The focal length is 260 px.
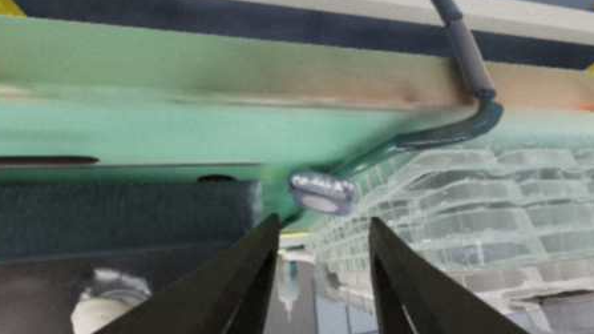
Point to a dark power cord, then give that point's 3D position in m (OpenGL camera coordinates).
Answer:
(448, 13), at (0.067, 0.067, -0.104)

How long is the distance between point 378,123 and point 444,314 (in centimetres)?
7.1

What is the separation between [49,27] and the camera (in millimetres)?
84

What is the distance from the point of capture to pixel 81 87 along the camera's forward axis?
0.079 metres

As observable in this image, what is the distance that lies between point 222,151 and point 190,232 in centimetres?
3.8

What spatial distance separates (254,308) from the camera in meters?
0.097

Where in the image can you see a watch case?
[320, 185]

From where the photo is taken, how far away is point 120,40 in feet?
0.280

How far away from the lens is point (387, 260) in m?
0.084

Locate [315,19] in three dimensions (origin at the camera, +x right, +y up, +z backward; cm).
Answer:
(7.3, 52.3, -88.8)

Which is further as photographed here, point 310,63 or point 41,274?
point 41,274

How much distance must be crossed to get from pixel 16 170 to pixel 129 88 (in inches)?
3.63

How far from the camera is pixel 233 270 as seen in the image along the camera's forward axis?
0.232ft

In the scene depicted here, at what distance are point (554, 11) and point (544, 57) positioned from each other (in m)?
0.643

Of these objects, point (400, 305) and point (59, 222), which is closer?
point (400, 305)

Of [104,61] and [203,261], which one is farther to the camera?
[203,261]

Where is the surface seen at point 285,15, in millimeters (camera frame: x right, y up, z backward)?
(-33, 522, -874)

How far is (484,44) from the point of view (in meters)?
1.006

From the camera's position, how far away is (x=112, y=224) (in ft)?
0.405
